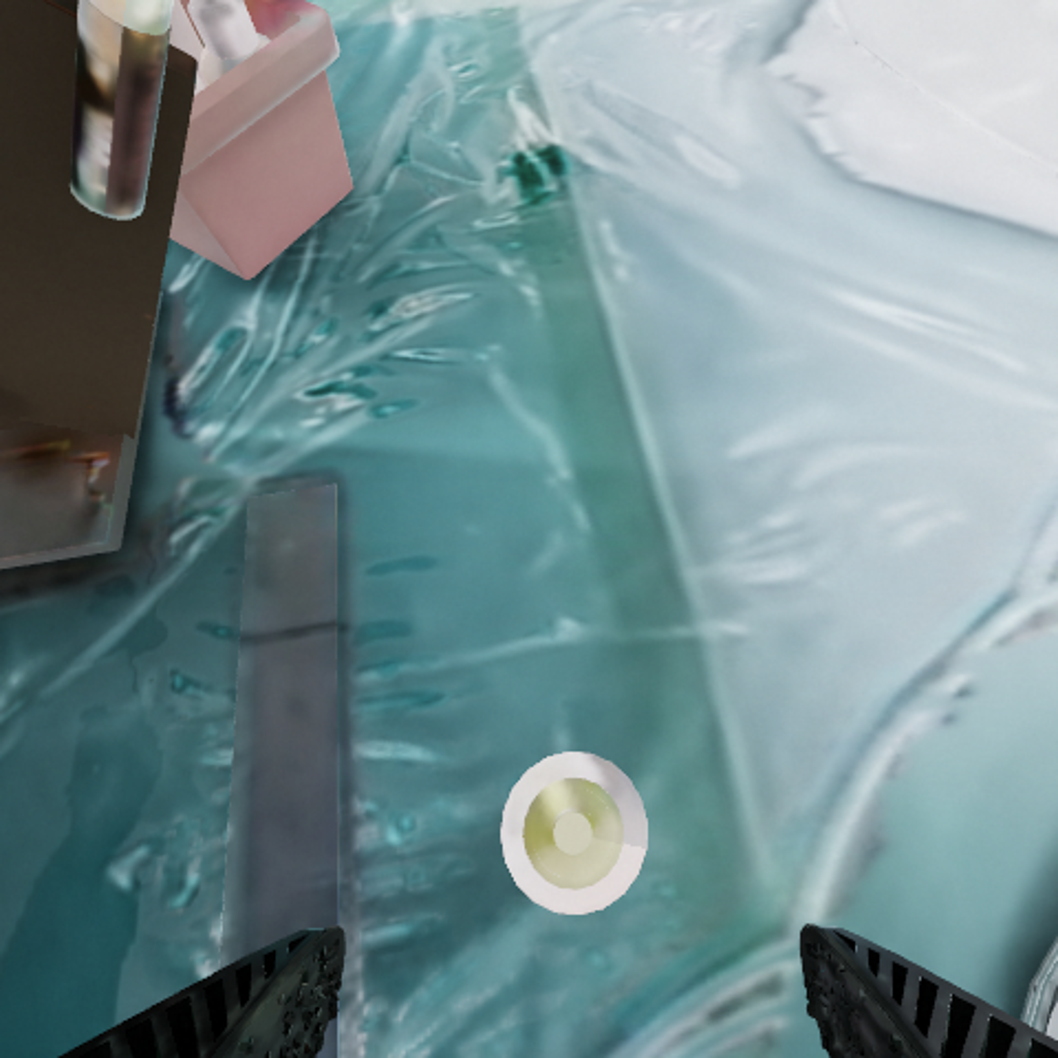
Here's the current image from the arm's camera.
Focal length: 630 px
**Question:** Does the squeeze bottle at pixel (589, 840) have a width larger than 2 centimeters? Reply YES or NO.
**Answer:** YES

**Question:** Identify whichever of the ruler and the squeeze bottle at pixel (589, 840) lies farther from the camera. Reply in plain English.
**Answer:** The ruler, I'd say.

